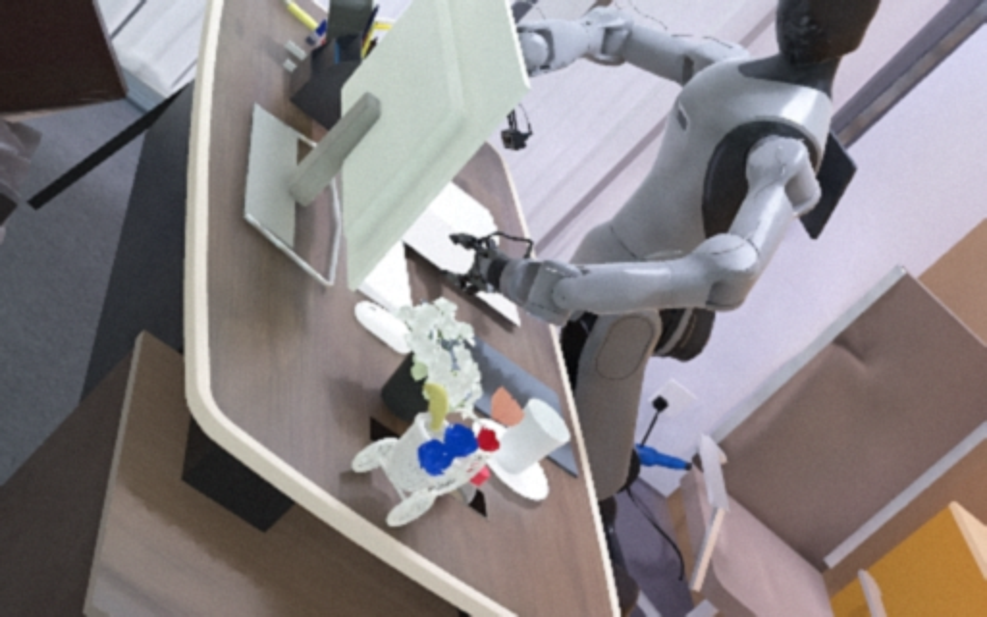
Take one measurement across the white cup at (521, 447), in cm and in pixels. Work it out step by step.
Actual size ≈ 12.9 cm
Edges: (501, 468), (557, 412)
Size in the image = √((557 - 501)² + (468 - 412)²) = 79 px
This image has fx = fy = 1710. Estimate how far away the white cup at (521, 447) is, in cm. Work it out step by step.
Distance = focal length × actual size / size in the image = 1710 × 12.9 / 79 = 279.2 cm
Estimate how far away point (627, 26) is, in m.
3.677
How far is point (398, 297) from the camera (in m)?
2.851
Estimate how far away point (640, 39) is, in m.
3.646
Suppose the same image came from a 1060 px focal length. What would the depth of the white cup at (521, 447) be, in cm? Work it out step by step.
Distance = focal length × actual size / size in the image = 1060 × 12.9 / 79 = 173.1 cm
